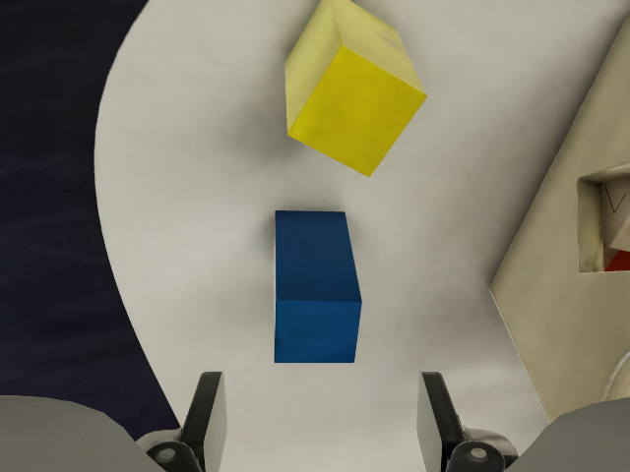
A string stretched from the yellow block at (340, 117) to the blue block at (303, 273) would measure 6.9 centimetres.
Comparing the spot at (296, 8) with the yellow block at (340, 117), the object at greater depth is the spot at (296, 8).
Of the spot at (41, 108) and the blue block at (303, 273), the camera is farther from the spot at (41, 108).
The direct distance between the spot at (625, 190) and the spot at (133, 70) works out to 17.9 centimetres.
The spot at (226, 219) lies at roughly 25.8 centimetres from the camera.
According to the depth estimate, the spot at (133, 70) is 22.1 centimetres from the camera.
